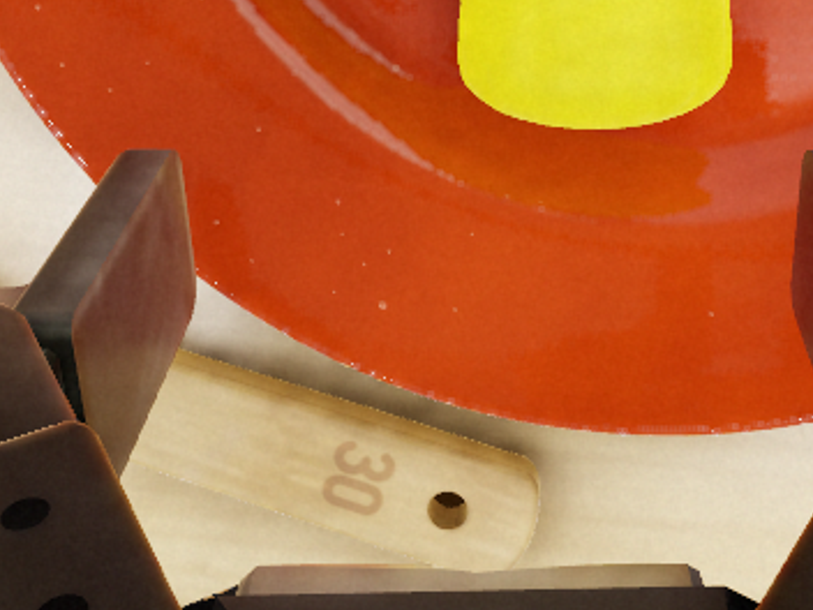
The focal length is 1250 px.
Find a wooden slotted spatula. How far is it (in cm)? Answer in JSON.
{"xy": [342, 440], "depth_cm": 23.4}
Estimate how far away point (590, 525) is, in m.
0.246
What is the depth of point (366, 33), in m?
0.226
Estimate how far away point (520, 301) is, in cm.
21.8
